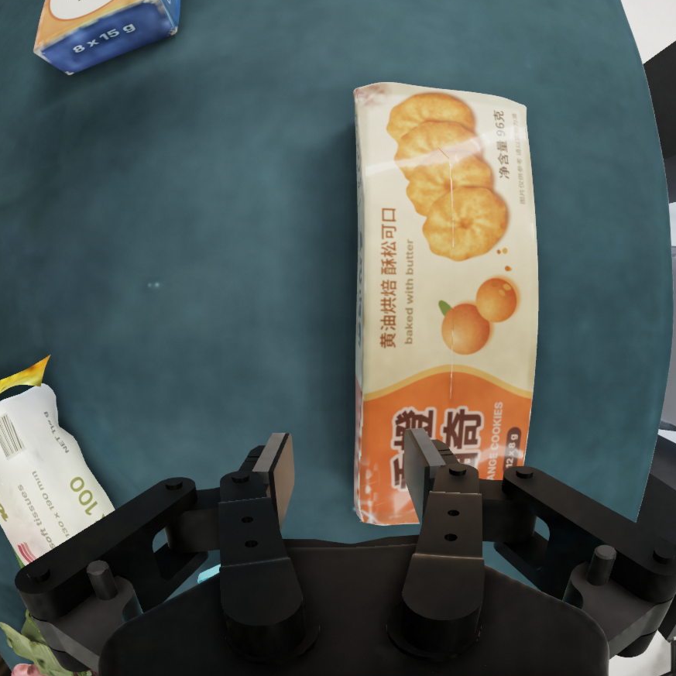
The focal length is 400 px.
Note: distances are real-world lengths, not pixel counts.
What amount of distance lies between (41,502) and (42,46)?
0.30 m

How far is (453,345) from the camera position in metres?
0.18

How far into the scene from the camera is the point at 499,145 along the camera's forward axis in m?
0.17

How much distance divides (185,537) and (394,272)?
0.446 feet

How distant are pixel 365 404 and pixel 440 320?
5.2 centimetres

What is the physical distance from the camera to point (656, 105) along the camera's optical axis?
0.32 meters

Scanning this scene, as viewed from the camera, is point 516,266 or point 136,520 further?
point 516,266

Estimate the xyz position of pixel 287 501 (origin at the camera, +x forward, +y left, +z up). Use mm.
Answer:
(131, 18, -57)

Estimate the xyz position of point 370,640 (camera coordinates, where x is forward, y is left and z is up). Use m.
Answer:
(0.048, -0.005, -0.045)

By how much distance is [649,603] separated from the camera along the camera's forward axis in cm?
4.8

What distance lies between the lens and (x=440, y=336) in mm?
181

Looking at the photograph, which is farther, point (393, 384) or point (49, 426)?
point (49, 426)

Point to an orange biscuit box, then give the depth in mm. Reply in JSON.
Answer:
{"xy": [451, 306], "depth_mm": 180}

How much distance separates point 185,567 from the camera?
9.0 cm

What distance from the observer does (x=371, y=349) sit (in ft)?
0.59

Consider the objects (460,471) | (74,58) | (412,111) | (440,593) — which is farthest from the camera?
(74,58)

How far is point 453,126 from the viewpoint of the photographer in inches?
6.72

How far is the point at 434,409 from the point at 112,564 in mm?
151
